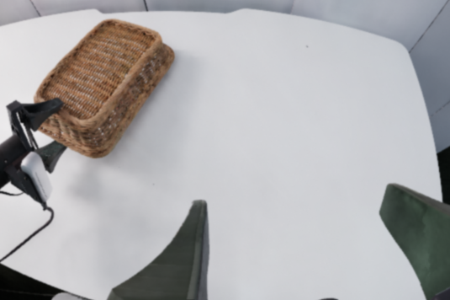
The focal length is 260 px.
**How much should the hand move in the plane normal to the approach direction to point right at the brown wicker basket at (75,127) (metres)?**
Left by 0.255 metres, then down by 0.032 metres

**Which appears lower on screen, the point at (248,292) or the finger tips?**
The point at (248,292)

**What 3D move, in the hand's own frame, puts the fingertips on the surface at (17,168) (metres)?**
Left by 0.326 metres, then down by 0.063 metres, then forward by 0.181 metres

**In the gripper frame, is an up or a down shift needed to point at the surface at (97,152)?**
Down

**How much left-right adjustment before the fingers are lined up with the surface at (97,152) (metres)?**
Left by 0.229 metres

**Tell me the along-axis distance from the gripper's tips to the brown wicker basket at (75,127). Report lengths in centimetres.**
~26.3 centimetres

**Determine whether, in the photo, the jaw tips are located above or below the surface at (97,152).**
Below

